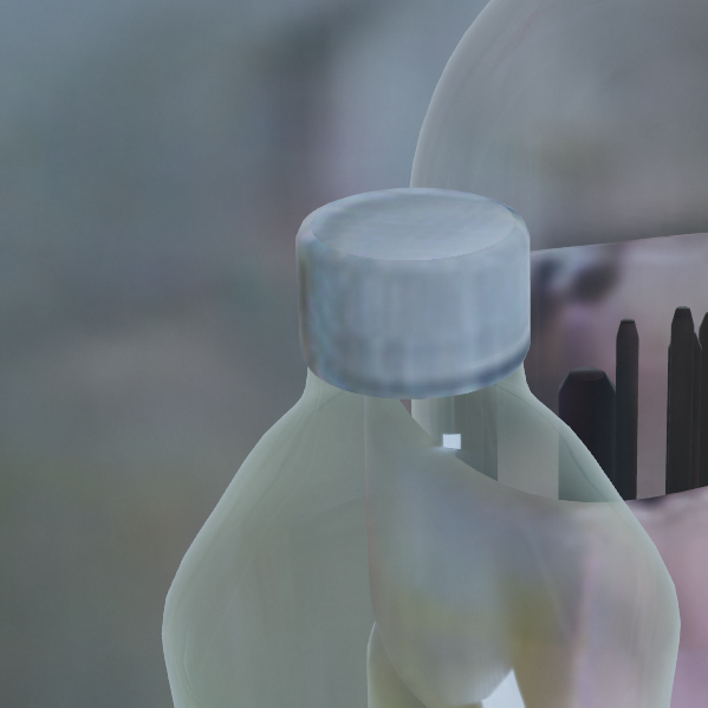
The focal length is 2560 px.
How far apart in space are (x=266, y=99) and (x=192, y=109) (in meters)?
0.017

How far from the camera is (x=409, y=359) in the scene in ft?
1.059

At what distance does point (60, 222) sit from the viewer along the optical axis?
0.551m

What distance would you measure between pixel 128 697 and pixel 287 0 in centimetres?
17.7

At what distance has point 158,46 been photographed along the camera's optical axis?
52.5cm

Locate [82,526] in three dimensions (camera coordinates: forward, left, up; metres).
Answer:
(0.581, 0.061, -0.039)

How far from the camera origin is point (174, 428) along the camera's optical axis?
0.561 m

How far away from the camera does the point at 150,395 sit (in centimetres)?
56.0

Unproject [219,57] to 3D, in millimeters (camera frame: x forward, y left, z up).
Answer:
(521, 27, 60)

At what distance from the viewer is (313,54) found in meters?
0.512

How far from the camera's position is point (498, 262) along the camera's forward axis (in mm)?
322

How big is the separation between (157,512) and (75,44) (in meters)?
0.108

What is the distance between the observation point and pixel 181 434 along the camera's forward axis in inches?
22.08

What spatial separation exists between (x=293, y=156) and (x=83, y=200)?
2.04 inches

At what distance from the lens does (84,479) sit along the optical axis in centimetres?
57.6

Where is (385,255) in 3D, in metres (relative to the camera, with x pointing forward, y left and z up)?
(0.321, -0.004, 0.012)

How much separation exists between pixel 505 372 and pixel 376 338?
0.061 feet

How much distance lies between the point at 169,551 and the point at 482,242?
26.3 cm
